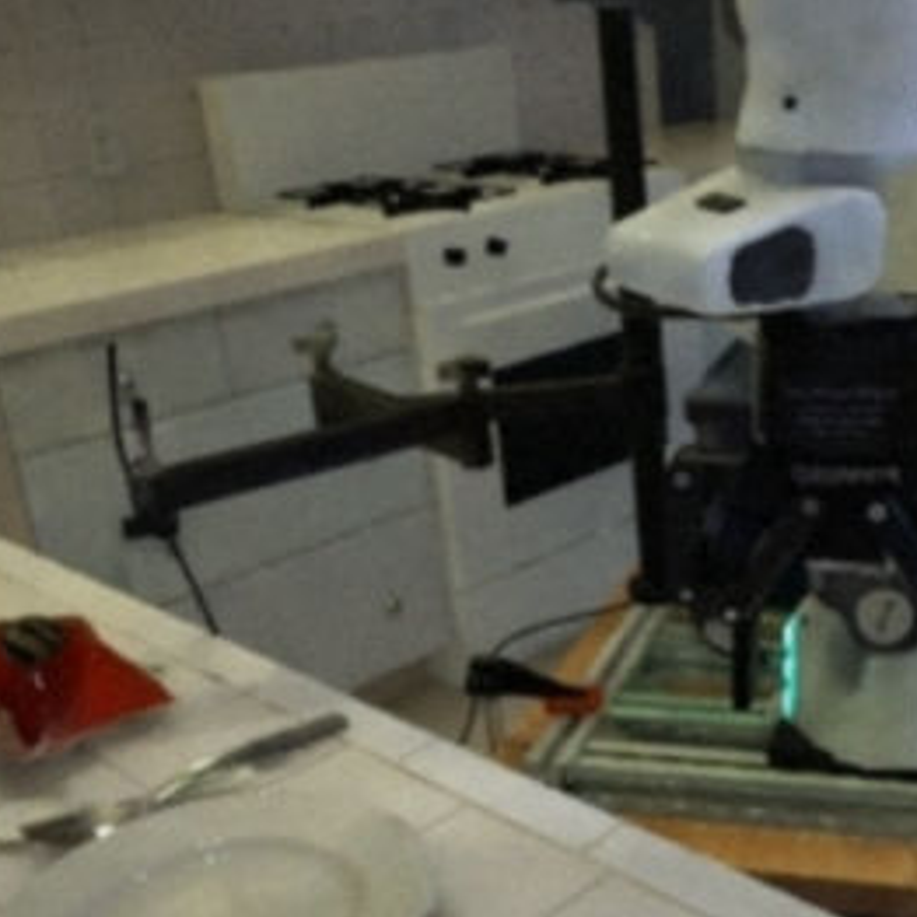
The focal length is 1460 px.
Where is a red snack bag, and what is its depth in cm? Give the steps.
Position in the image: (43, 666)
Endpoints: (30, 616), (46, 755)
Apparent size = sqrt((46 - 30)^2 + (755 - 616)^2) = 140 px
Physical size ≈ 8.7 cm
Distance from the camera = focal length * physical size / apparent size = 1460 * 8.7 / 140 = 90.7 cm
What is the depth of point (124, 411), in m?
2.278
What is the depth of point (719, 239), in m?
0.453
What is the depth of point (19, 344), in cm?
210.9
